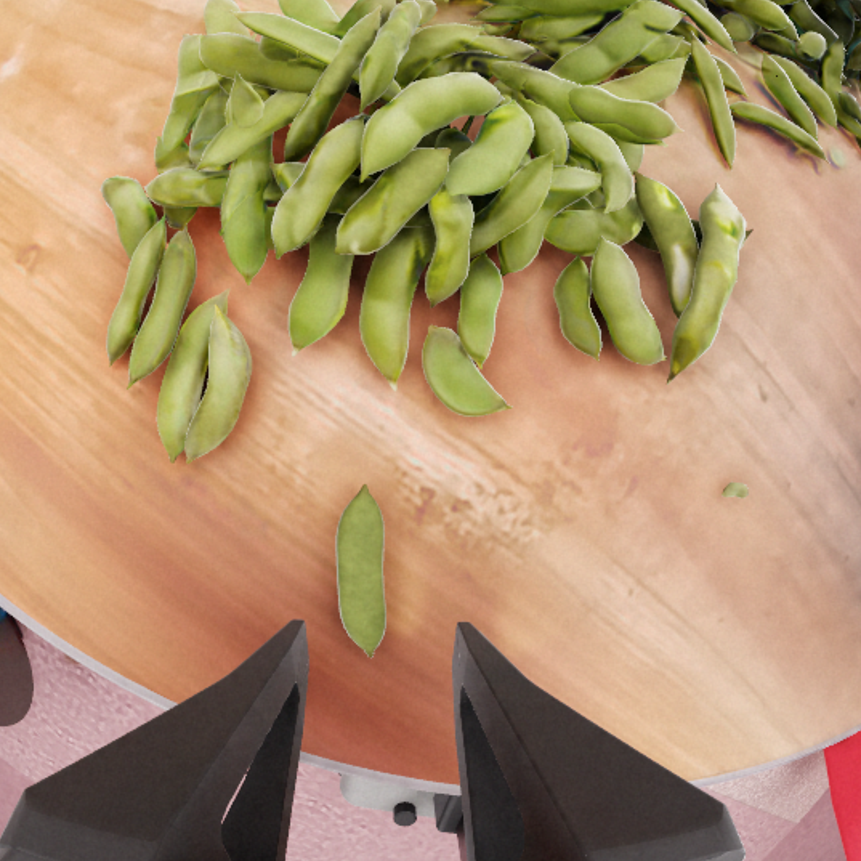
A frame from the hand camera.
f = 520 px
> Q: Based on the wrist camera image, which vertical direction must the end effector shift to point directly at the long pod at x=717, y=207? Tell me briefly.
Should be up.
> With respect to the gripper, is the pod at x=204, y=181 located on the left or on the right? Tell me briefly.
Left, that's it.
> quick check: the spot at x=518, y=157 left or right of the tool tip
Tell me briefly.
Looks like right.
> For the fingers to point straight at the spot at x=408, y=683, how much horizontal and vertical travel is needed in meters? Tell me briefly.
Approximately 0.008 m to the right and 0.040 m down.
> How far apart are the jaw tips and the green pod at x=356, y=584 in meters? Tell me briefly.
The gap is 0.028 m.
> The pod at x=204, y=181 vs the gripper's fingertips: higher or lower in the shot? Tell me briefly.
The pod at x=204, y=181 is higher in the shot.
